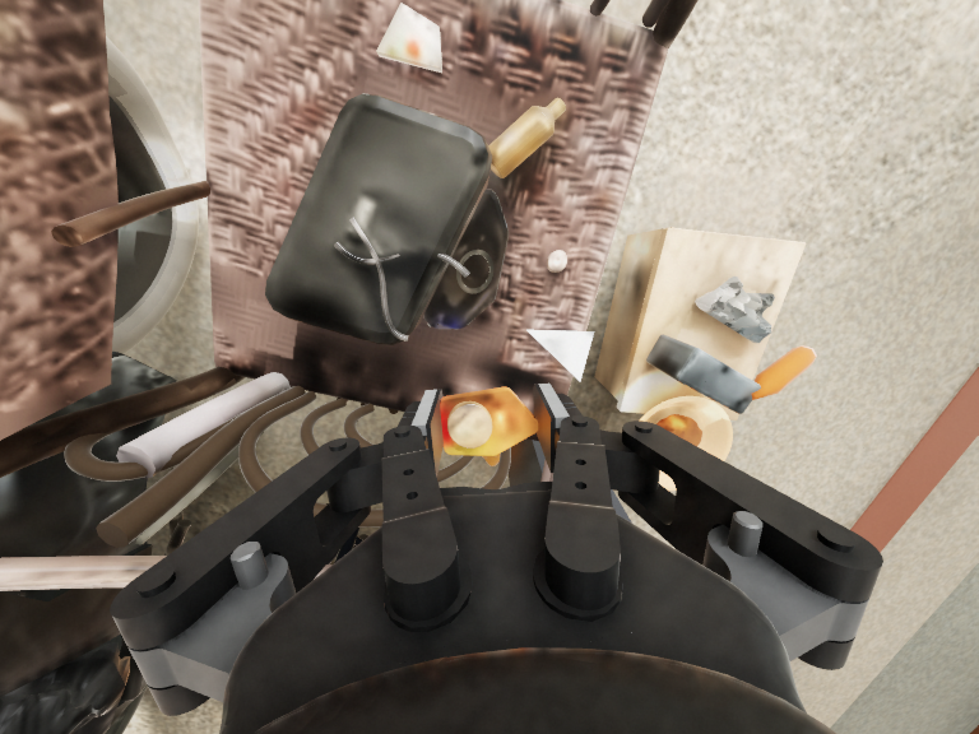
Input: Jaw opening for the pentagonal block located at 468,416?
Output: about 4.0 centimeters
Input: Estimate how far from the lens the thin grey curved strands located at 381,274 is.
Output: about 34.8 centimeters
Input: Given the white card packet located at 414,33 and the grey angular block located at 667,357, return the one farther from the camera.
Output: the grey angular block
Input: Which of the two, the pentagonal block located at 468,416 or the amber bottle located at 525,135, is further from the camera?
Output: the amber bottle
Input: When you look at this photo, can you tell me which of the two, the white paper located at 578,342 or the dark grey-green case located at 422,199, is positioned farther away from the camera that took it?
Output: the white paper
